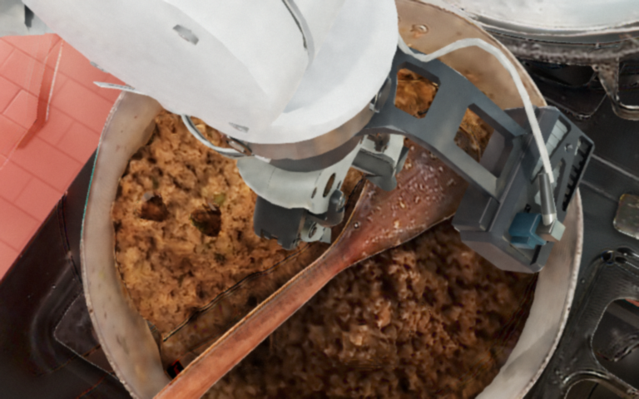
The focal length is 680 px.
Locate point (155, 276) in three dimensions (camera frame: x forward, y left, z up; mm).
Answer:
(487, 117, -55)

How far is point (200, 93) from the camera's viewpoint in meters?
0.163

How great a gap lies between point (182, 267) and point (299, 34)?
14.33 inches

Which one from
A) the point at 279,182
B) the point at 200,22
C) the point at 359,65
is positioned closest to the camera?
the point at 200,22

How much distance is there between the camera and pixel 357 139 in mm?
287

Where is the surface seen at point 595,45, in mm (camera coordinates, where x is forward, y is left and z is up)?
(506, -204, 114)

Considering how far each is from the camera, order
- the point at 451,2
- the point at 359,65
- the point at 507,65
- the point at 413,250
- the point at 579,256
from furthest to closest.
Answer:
the point at 451,2 → the point at 413,250 → the point at 579,256 → the point at 507,65 → the point at 359,65

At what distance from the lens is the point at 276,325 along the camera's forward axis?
1.436 ft

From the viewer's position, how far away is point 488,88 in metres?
0.503

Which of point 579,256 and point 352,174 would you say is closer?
point 579,256

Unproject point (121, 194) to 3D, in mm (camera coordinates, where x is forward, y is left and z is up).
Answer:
(490, 143, 4)

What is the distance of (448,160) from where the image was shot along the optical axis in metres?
0.267

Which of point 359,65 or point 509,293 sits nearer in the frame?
point 359,65

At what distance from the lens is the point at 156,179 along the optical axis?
49.1 cm

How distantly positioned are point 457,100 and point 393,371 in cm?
26.0

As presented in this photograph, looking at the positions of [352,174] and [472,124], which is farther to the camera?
[472,124]

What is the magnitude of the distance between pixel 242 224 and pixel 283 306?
0.072m

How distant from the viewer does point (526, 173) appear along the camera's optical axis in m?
0.282

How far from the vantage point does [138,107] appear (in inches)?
19.21

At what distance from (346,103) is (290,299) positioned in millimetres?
244

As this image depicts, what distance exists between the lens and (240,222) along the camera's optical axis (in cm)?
48.0

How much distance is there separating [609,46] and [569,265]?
0.596 feet

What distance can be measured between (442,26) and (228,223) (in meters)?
0.204
